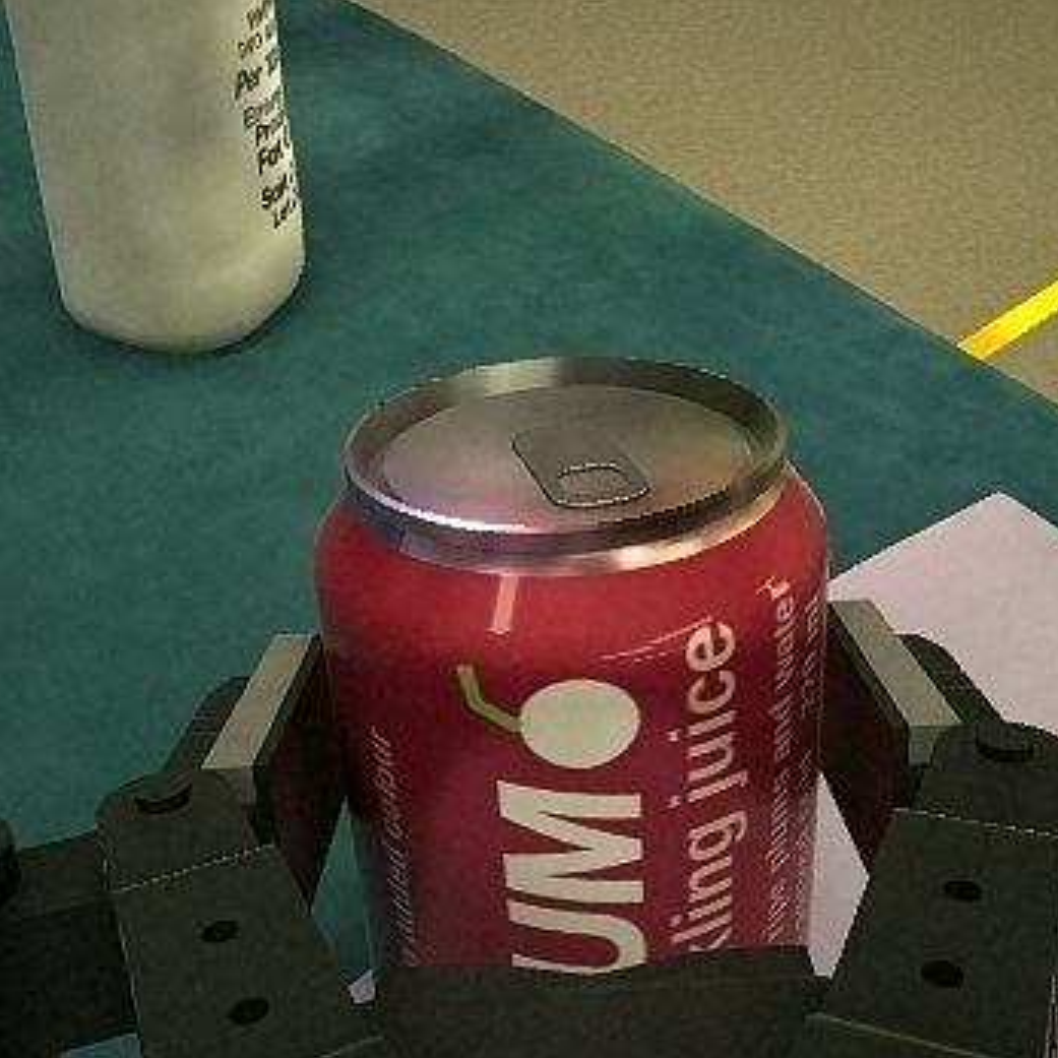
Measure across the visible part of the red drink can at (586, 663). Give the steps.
Physical size ≈ 5.5 cm
Edge pixels: (326, 674), (826, 654)
Apparent size = √((826 - 326)² + (674 - 654)²) = 500 px
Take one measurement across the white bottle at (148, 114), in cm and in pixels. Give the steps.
Physical size ≈ 6.2 cm
Edge pixels: (27, 130), (283, 98)
Apparent size = √((283 - 27)² + (130 - 98)²) = 258 px
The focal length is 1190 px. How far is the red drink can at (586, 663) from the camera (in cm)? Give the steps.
Distance = focal length × physical size / apparent size = 1190 × 5.5 / 500 = 13.1 cm
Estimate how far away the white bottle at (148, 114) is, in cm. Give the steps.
Distance = focal length × physical size / apparent size = 1190 × 6.2 / 258 = 28.6 cm
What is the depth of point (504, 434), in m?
0.142
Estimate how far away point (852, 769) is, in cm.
13.2
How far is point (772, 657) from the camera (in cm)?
12.3
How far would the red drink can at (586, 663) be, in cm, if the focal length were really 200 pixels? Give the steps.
Distance = focal length × physical size / apparent size = 200 × 5.5 / 500 = 2.2 cm
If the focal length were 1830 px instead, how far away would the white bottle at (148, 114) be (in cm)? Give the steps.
Distance = focal length × physical size / apparent size = 1830 × 6.2 / 258 = 44.0 cm
